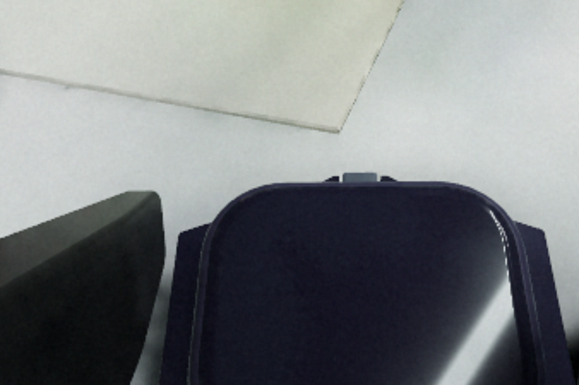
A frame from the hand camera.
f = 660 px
sideways alignment to the spot at <331, 202>: left by 0.006 m
the spot at <331, 202> forward separation from the fingertips along the gripper's pointing direction: 0.016 m
